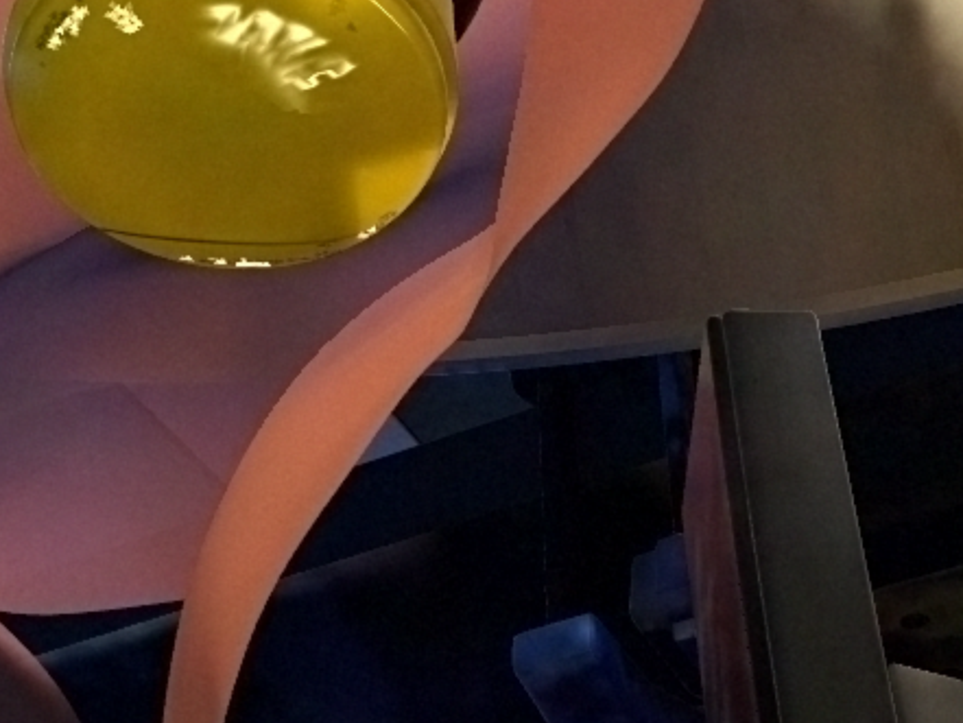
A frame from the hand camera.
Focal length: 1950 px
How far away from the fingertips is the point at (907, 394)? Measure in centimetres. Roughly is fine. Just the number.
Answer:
27
